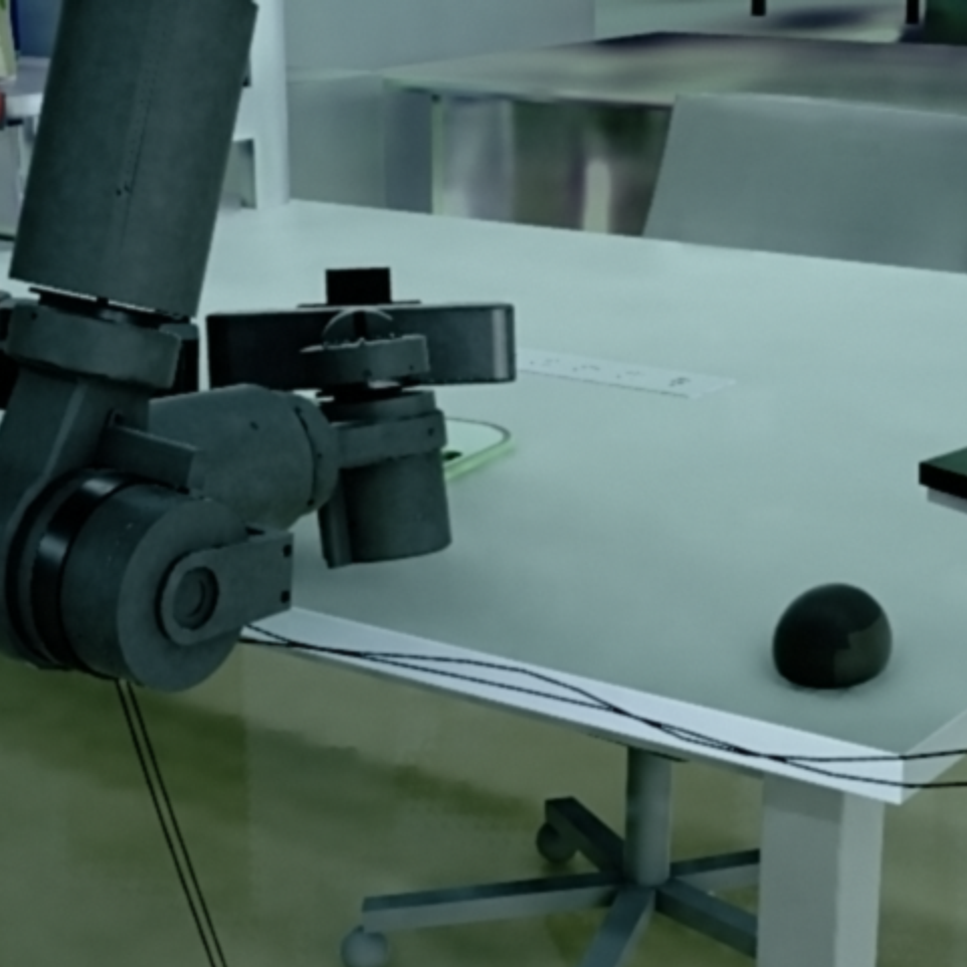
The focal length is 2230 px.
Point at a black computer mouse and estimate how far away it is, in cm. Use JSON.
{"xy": [819, 624], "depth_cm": 114.0}
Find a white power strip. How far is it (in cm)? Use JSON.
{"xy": [527, 362], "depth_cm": 184.6}
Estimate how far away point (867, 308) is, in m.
2.058
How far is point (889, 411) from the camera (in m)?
1.689
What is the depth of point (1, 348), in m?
1.439
